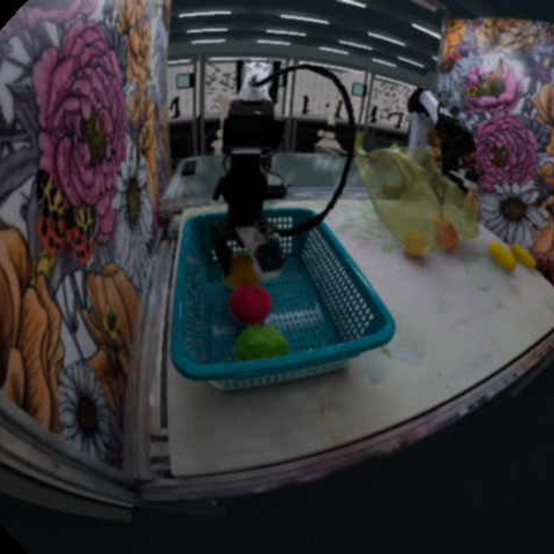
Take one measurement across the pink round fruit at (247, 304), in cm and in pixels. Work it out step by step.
Actual size ≈ 6.4 cm
Opposite edges: (228, 304), (271, 304)
Size in the image = 271 - 228 = 43 px
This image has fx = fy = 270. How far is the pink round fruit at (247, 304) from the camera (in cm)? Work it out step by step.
Depth = focal length * actual size / size in the image = 270 * 6.4 / 43 = 40.2 cm
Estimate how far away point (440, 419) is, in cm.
32.8
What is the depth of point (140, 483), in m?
0.217
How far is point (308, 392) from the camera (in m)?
0.336
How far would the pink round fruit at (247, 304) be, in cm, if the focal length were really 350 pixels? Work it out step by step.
Depth = focal length * actual size / size in the image = 350 * 6.4 / 43 = 52.1 cm
